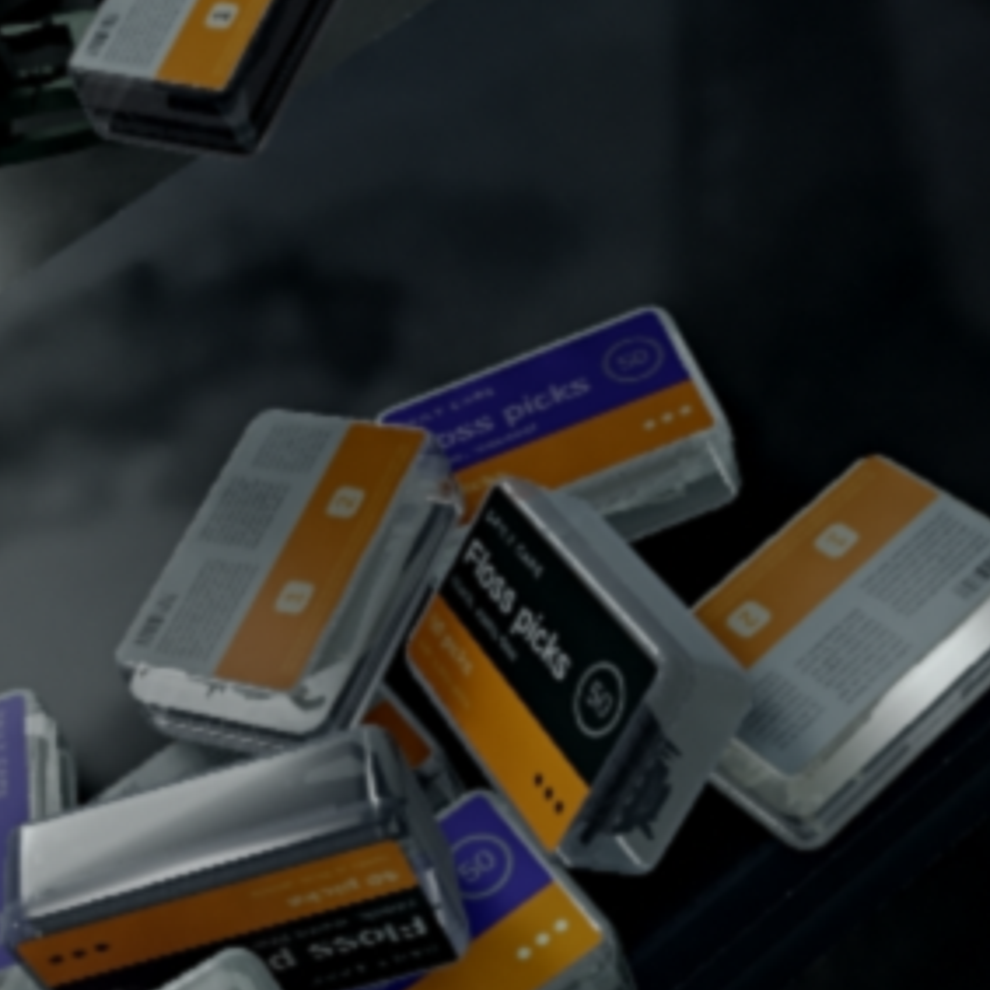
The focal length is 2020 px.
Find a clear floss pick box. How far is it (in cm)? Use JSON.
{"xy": [299, 554], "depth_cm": 49.0}
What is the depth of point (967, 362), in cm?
55.0
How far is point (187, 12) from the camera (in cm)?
57.3
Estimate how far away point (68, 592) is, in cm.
58.9
